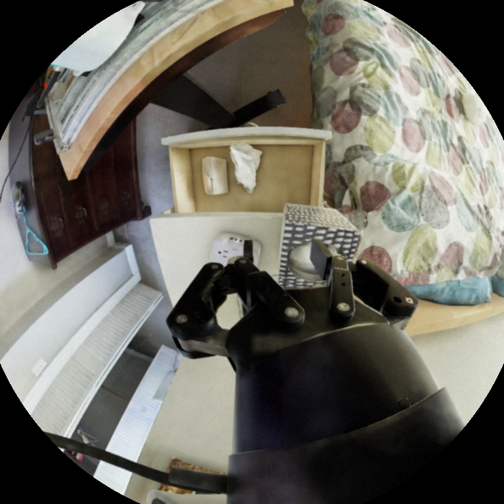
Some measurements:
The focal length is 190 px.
Relative to where the gripper currently aims, the white paper towel near x=244, y=173 lies 4.0cm to the left and 5.0cm up.
To line the gripper up with the spot at pixel x=235, y=130, it needs to move 5.7cm to the left.
With the gripper as reference, the spot at pixel x=308, y=259 sits to the right.
The fingertips would draw level with the white paper towel near x=244, y=173 after a forward move of 34.5cm.
In the eye-in-hand camera, the up/down gap between the gripper's aim and the spot at pixel x=209, y=52 is 32.0cm up.
The TCP must translate sideways to align with the spot at pixel x=209, y=52, by 10.5cm to the left.
In the tool frame, the up-or-down offset from the tool line to the spot at pixel x=308, y=259 is 6.0cm down.
Along where the gripper points, the separation between its tips and the spot at pixel x=209, y=52 is 19.9cm.
